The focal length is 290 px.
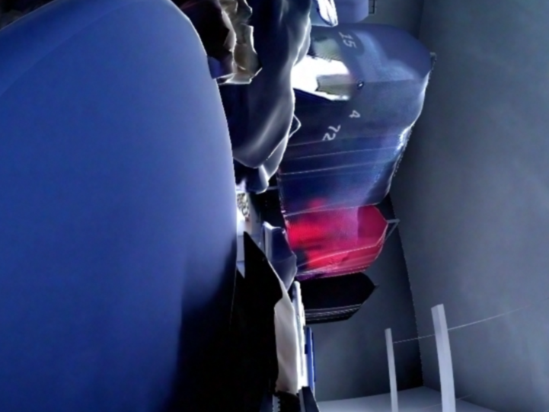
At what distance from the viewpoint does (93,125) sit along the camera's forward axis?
9.1 cm

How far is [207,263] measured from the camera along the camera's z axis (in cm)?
20.8

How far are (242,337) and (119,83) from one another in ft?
0.771

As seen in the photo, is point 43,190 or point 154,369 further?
point 154,369

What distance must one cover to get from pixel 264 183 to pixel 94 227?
58.4 cm

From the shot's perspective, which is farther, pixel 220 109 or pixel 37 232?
pixel 220 109

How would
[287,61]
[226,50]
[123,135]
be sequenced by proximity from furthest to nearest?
[287,61] > [226,50] > [123,135]

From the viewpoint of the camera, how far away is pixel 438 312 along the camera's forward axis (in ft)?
5.266

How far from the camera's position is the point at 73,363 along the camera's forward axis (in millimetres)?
68

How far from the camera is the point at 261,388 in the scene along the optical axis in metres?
0.191

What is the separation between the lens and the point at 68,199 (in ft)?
0.256

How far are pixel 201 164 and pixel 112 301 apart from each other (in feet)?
0.452

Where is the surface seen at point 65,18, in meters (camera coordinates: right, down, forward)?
(-0.076, -0.068, 0.069)

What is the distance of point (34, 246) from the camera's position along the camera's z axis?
6.2 cm

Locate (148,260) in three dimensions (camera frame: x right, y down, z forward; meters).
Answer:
(-0.061, 0.026, 0.129)

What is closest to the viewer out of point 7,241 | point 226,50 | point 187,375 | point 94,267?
point 7,241

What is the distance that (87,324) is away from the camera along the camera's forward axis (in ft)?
0.260

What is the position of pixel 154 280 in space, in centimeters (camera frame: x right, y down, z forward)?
(-6.0, 3.7, 13.1)

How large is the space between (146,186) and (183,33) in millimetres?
128

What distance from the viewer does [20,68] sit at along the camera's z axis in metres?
0.054

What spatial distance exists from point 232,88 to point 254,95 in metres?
0.039

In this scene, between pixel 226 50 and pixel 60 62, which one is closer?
pixel 60 62

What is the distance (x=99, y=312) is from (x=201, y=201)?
0.426 feet
